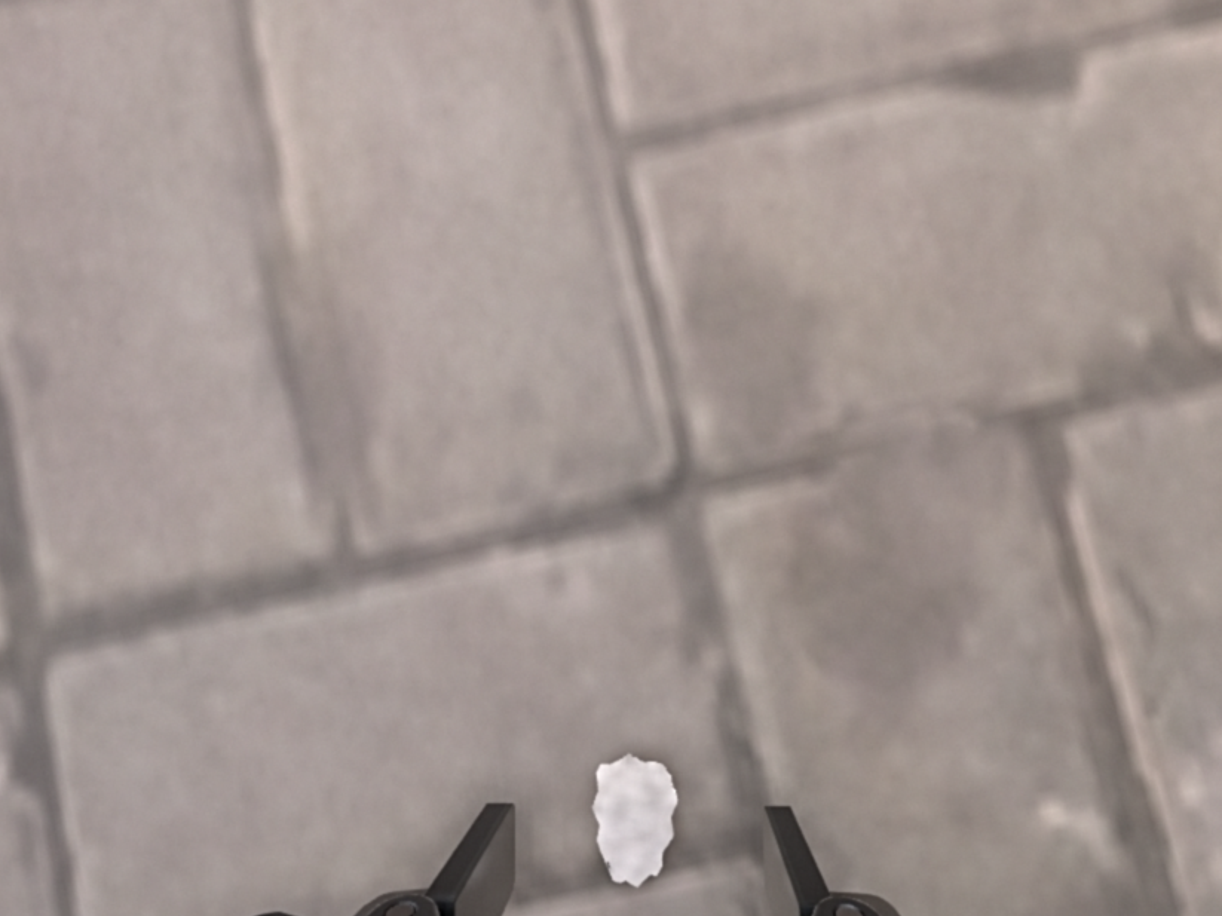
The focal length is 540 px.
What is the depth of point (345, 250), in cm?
16.1
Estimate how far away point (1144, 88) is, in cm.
15.5
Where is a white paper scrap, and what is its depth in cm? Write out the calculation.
Location: (622, 841)
Opposite edges: (625, 880), (640, 760)
Size in pixels = √((640 - 625)² + (880 - 760)²) = 121 px
Physical size ≈ 3.3 cm
Distance from the camera = focal length · physical size / size in pixels = 540 · 3.3 / 121 = 14.7 cm
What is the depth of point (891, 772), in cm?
15.1
